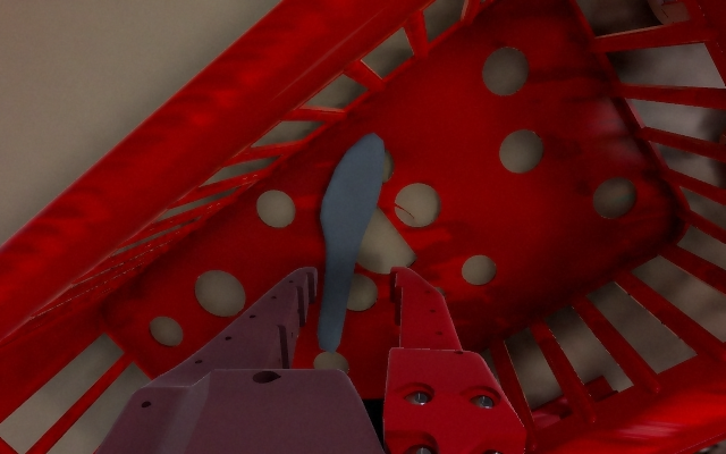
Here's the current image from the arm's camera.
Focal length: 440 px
Query: What's nearer the fingertips, point <180, 253> or point <49, 20>? Tell me briefly.
Result: Closer one's point <180, 253>.
Query: What is the Euclidean distance from the gripper fingertips to point <613, 15>? Tell me briefly.
Result: Looks like 0.110 metres.
